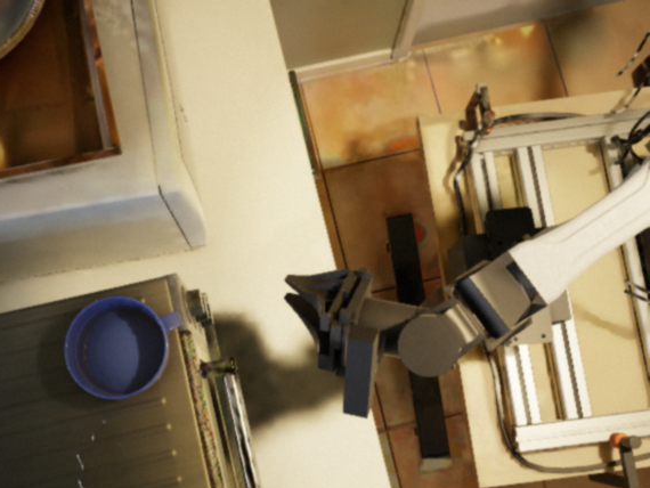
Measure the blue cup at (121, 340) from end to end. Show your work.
Physical size ~ 10.7 cm
Edges: (104, 397), (134, 298)
Size in the image = sqrt((134 - 104)**2 + (397 - 298)**2) = 103 px
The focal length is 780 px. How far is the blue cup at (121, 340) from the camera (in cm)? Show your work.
Distance = focal length * physical size / size in the image = 780 * 10.7 / 103 = 81.0 cm
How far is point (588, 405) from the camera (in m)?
1.21
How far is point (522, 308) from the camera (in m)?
0.77
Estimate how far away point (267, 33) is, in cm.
120.3
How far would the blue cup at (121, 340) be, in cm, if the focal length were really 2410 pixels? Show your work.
Distance = focal length * physical size / size in the image = 2410 * 10.7 / 103 = 250.4 cm
